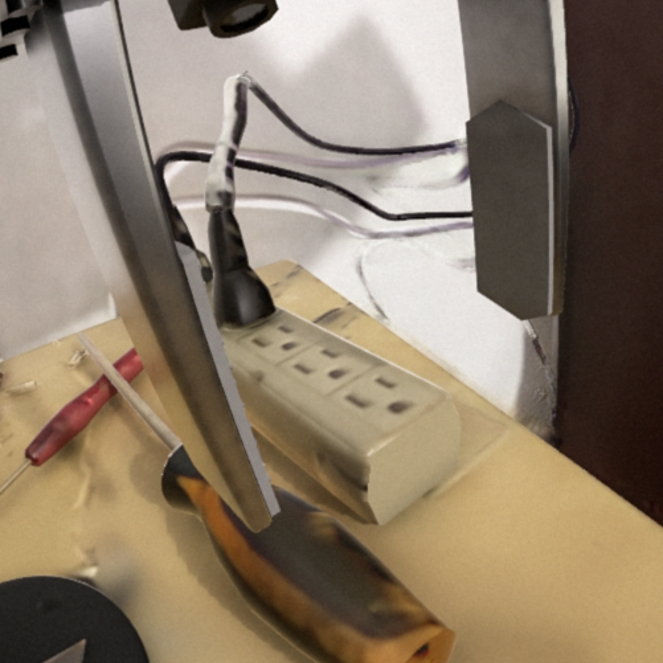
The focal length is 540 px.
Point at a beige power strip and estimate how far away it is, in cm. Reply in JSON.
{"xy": [295, 385], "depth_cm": 19.0}
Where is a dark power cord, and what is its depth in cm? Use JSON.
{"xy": [256, 88], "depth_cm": 27.9}
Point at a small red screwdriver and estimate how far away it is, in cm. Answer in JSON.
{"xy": [78, 409], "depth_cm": 23.1}
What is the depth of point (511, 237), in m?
0.13
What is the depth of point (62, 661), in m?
0.12
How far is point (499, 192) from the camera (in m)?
0.13
